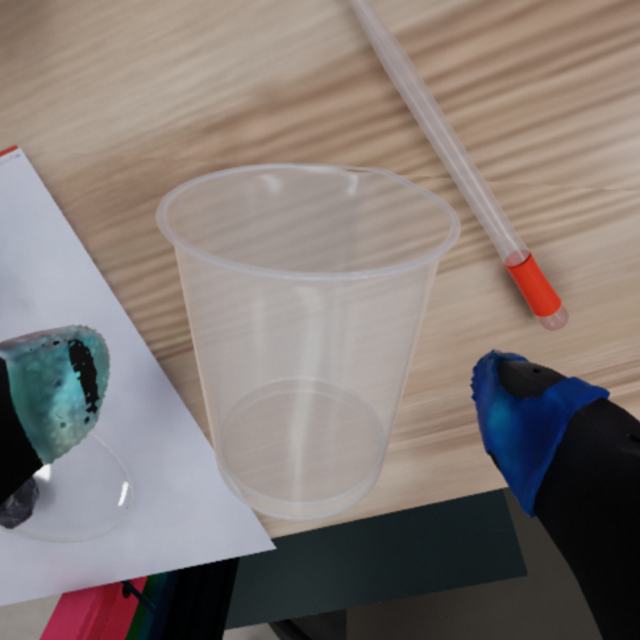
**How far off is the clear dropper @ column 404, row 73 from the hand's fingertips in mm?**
The gap between the jaw tips and the clear dropper @ column 404, row 73 is about 83 mm.

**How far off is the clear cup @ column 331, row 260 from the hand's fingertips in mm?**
The gap between the jaw tips and the clear cup is about 56 mm.

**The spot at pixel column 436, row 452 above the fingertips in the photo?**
No.

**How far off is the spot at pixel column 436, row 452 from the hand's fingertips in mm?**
The gap between the jaw tips and the spot at pixel column 436, row 452 is about 125 mm.

